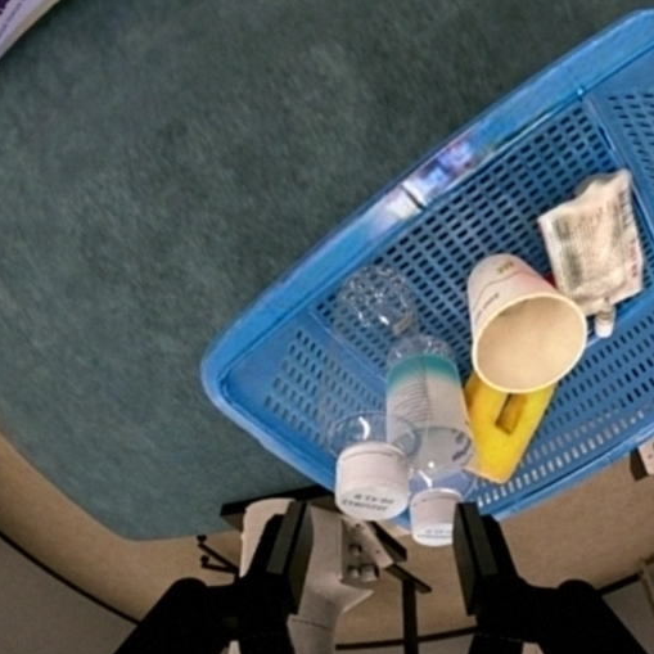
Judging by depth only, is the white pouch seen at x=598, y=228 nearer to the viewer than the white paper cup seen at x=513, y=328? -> yep
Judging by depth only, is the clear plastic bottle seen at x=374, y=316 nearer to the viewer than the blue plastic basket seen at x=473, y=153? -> nope
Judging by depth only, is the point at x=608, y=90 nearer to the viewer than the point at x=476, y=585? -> nope
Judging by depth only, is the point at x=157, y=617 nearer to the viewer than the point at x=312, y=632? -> yep
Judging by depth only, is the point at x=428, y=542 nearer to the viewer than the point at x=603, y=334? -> yep
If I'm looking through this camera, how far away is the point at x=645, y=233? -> roughly 23.7cm
